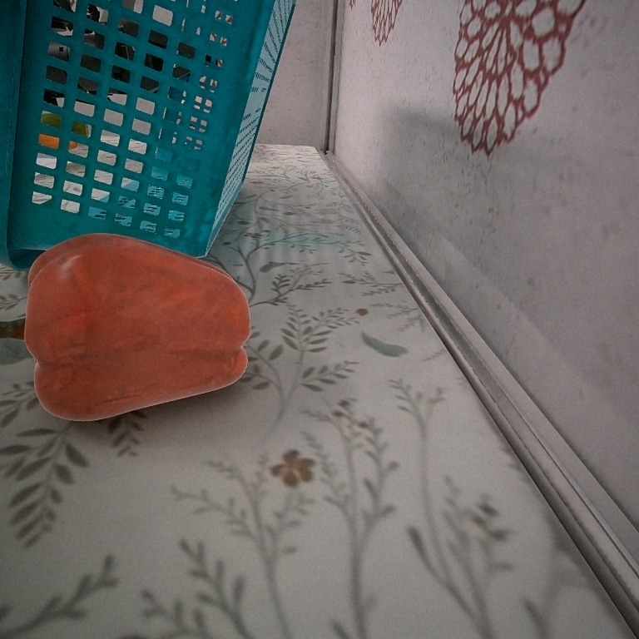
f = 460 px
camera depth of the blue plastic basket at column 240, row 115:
25.4 cm.
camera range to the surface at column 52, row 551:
12.0 cm.
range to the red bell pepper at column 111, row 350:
14.0 cm.
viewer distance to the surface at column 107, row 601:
10.9 cm.
